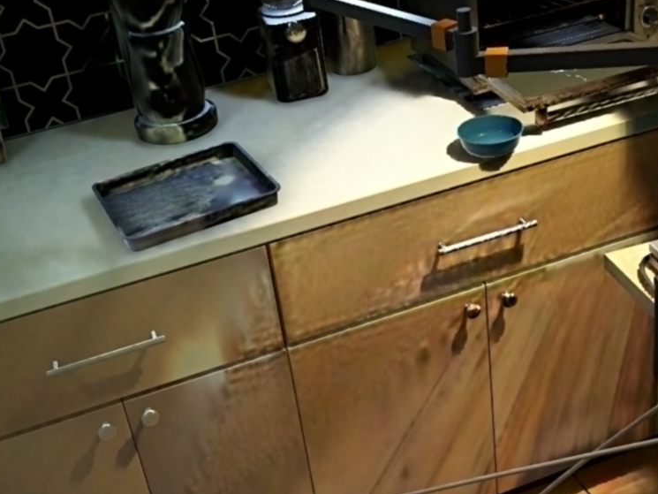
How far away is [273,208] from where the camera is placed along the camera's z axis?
1697 millimetres

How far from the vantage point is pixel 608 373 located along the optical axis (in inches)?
82.91

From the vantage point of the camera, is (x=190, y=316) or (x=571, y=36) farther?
(x=571, y=36)

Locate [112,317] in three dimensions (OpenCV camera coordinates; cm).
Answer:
(-35.4, 11.6, 163.5)

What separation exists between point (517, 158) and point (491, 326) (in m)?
0.35

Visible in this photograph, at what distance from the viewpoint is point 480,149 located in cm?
172.6

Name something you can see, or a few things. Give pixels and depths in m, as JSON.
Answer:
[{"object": "counter drawer", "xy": [334, 280], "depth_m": 1.753}, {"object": "black baking tray", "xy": [245, 186], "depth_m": 1.775}, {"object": "teal bowl", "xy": [498, 139], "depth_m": 1.798}, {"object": "coffee grinder", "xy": [283, 27], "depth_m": 1.986}]

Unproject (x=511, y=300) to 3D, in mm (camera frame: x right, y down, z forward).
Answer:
(344, 100, 1878)

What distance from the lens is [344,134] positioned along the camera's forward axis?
75.14 inches

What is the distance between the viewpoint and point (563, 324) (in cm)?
199.5

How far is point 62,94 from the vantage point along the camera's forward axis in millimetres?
2092

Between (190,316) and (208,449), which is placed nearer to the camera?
(190,316)

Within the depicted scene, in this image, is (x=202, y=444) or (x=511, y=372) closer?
(x=202, y=444)

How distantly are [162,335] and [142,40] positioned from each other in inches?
22.70

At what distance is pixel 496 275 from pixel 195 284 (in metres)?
0.58

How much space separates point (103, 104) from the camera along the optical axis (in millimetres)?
2133

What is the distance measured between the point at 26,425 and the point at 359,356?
60.0 centimetres

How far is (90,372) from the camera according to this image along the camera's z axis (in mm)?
1669
